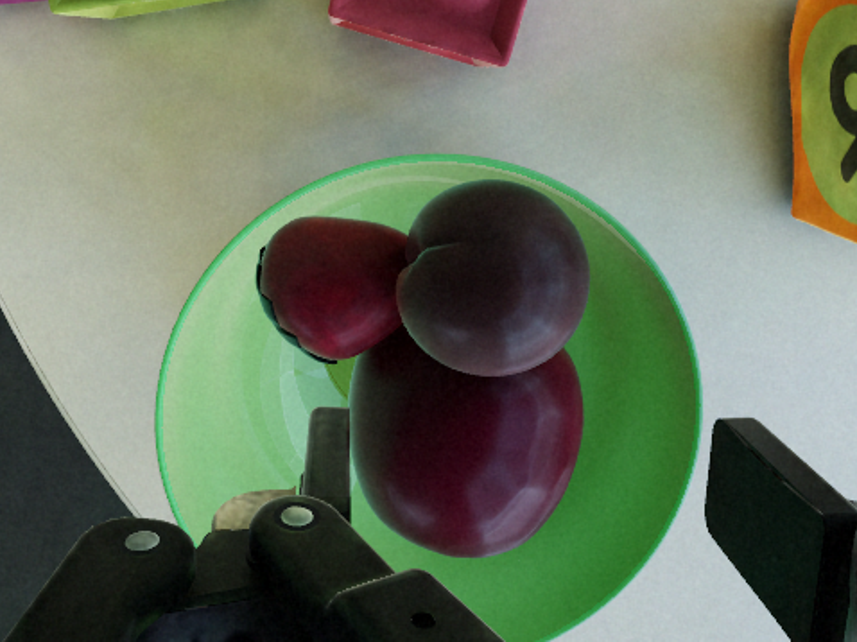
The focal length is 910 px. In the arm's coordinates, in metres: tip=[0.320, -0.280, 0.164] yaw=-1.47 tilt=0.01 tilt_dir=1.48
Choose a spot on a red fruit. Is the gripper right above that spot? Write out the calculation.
Red fruit: at (339, 262)
Where the gripper would land: (478, 346)
Error right in the image ~ -0.036 m
Error up in the image ~ 0.015 m
Image right, in the arm's axes = (cos(yaw), sin(yaw)) = (cos(-1.47), sin(-1.47)) = (0.101, -0.995)
Image up, in the arm's axes = (-sin(yaw), cos(yaw)) = (0.995, 0.101)
Move = error right * image right + error up * image up = -0.036 * (0.101, -0.995) + 0.015 * (0.995, 0.101) = (0.011, 0.037) m
New position = tip + move = (0.320, -0.280) + (0.011, 0.037) = (0.331, -0.243) m
Length of the move = sqrt(0.011**2 + 0.037**2) = 0.039 m
Lined up (within 0.02 m)? 0.039 >= 0.02, so no
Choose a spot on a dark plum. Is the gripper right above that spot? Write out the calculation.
Dark plum: at (488, 246)
Where the gripper would land: (478, 346)
Error right in the image ~ 0.003 m
Error up in the image ~ 0.026 m
Image right, in the arm's axes = (cos(yaw), sin(yaw)) = (cos(-1.47), sin(-1.47)) = (0.101, -0.995)
Image up, in the arm's axes = (-sin(yaw), cos(yaw)) = (0.995, 0.101)
Move = error right * image right + error up * image up = 0.003 * (0.101, -0.995) + 0.026 * (0.995, 0.101) = (0.026, 0.000) m
New position = tip + move = (0.320, -0.280) + (0.026, 0.000) = (0.346, -0.280) m
Length of the move = sqrt(0.026**2 + 0.000**2) = 0.026 m
Lined up (within 0.02 m)? 0.026 >= 0.02, so no
